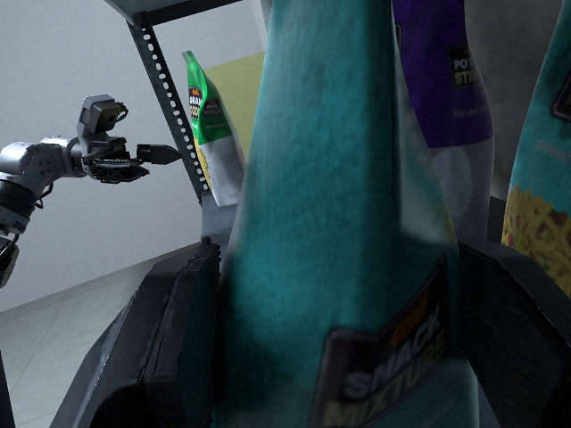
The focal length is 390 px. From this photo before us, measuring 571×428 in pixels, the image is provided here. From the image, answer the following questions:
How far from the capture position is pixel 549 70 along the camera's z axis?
0.610ft

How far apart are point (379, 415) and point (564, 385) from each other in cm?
2.9

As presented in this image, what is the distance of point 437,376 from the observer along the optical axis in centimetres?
7.7

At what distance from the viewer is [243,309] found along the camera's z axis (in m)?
0.07

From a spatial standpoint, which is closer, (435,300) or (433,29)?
(435,300)

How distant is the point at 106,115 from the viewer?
20.78 inches

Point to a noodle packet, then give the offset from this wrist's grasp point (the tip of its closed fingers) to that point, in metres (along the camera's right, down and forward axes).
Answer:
(219, 132), offset (-0.127, -0.152, 0.573)

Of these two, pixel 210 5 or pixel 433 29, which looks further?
pixel 210 5

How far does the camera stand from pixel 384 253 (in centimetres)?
4.6

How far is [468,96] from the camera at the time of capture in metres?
0.29

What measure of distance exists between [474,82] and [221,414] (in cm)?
29.8

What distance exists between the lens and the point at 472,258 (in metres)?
0.08

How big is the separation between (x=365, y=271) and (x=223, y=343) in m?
0.04

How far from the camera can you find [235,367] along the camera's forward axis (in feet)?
0.25

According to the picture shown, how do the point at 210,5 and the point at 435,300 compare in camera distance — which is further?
the point at 210,5

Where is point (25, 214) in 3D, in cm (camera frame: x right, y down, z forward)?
(-34.4, 0.1, 51.0)

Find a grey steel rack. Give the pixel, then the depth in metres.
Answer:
(177,135), 0.827 metres

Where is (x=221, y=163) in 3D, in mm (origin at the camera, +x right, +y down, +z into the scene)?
(-114, -90, 691)

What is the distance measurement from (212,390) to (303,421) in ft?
0.08
